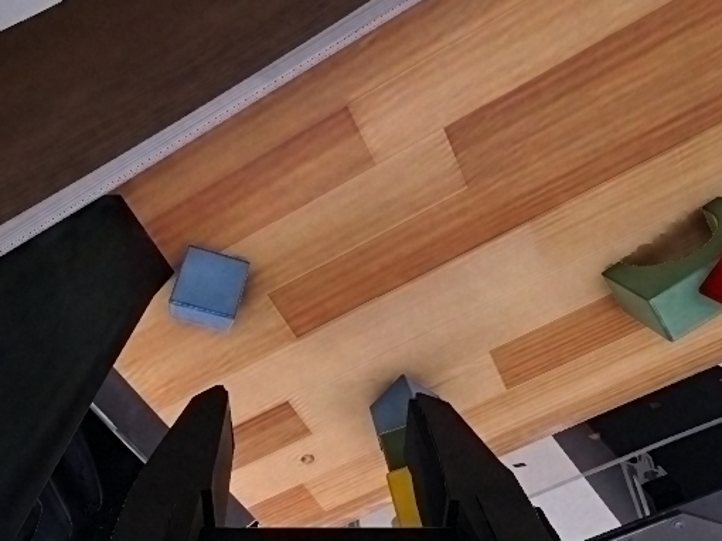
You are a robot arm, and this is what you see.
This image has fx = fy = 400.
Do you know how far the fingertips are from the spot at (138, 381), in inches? The spot at (138, 381) lies roughly 4.9 inches from the fingertips.
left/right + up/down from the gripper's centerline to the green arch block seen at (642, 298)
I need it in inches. Pointing the fingers straight at the green arch block seen at (642, 298) calls for a shift of 5.6 inches right and 0.6 inches up.
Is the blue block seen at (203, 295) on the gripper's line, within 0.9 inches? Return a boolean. False
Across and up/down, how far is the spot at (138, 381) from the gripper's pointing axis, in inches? To line the gripper up with the spot at (138, 381) in its own frame, it should move 3.6 inches left and 1.6 inches down.
